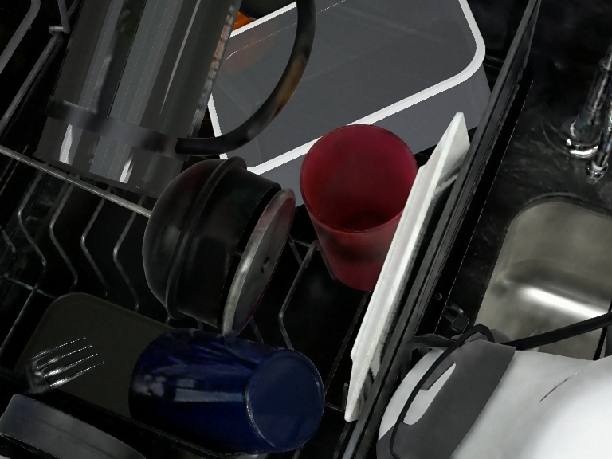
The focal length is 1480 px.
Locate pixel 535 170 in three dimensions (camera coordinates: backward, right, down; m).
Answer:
(-1.110, 0.173, -0.045)

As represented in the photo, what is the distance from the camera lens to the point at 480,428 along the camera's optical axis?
20.81 inches

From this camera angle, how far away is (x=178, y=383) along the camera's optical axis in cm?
86.1

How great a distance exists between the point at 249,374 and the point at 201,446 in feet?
0.22

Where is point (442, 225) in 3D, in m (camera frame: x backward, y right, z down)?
(-0.896, 0.083, -0.003)

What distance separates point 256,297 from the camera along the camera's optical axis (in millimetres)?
909

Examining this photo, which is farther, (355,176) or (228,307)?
(355,176)

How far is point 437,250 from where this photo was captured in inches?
35.55

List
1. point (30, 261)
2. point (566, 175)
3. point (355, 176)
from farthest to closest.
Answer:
1. point (566, 175)
2. point (30, 261)
3. point (355, 176)

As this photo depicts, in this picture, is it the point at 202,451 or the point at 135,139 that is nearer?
the point at 202,451

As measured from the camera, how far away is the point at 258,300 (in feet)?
3.01

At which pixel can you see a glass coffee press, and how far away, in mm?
[124,118], 921 mm

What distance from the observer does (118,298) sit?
3.412 ft

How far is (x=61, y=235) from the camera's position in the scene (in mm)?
1042

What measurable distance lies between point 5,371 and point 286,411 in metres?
0.17

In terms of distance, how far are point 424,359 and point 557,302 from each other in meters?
0.50

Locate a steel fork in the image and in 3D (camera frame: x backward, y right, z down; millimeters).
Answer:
(34, 380), at (-841, -154, 86)

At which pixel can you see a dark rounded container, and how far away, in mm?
(217,222), 843 mm

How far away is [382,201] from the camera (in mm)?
982
